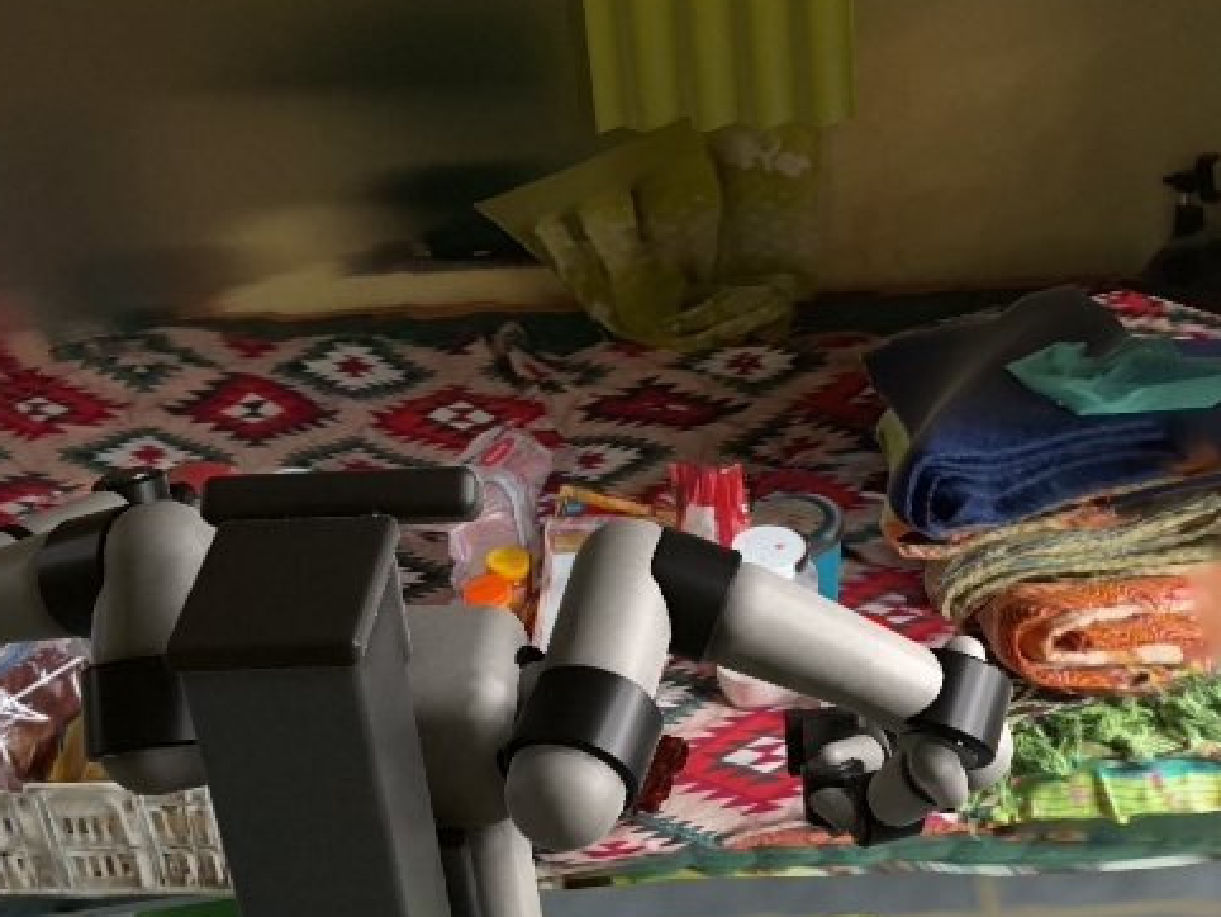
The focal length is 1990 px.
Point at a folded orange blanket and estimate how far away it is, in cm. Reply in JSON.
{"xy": [1151, 629], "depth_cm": 197.7}
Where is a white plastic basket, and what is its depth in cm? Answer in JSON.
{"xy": [62, 834], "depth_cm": 186.8}
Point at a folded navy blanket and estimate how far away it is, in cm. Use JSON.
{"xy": [1012, 474], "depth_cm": 208.3}
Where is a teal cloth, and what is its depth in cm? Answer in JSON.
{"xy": [1060, 383], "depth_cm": 215.1}
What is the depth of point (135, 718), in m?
1.326
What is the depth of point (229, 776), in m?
1.161
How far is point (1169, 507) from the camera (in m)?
2.108
